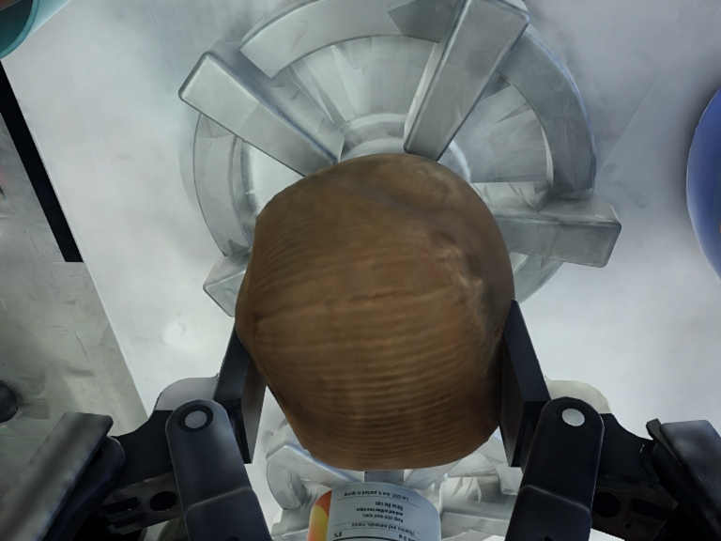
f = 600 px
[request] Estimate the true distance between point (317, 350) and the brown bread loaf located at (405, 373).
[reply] 0.018 meters
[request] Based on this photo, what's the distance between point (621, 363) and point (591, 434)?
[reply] 0.154 meters
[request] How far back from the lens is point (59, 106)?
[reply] 0.201 meters
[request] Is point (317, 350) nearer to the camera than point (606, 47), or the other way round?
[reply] Point (317, 350)
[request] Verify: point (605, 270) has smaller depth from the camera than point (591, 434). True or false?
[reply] False
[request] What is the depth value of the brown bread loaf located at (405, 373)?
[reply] 0.122 meters
